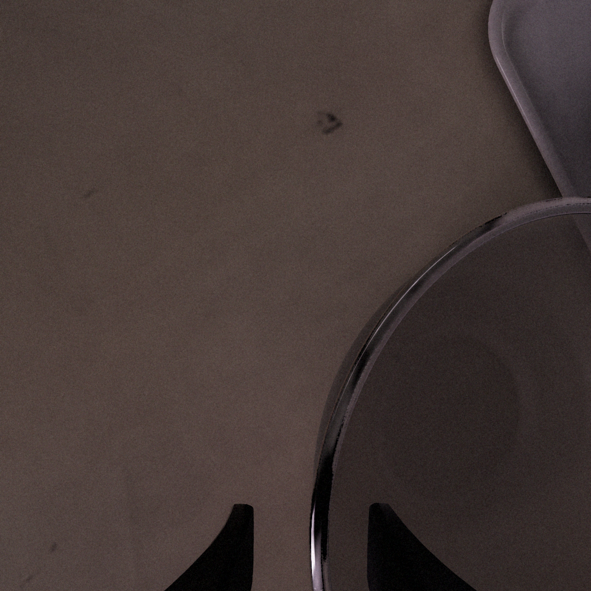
the spot at pixel x=224, y=522 distance from viewpoint - 7.6 inches
the spot at pixel x=32, y=147 distance from viewpoint - 6.5 inches
the spot at pixel x=87, y=472 distance from viewpoint - 6.9 inches
the spot at pixel x=56, y=79 distance from viewpoint - 6.5 inches
the spot at pixel x=196, y=297 distance from viewpoint - 7.3 inches
the spot at pixel x=440, y=138 distance from viewpoint - 8.7 inches
distance the spot at pixel x=32, y=147 to the spot at pixel x=502, y=109 - 9.3 inches
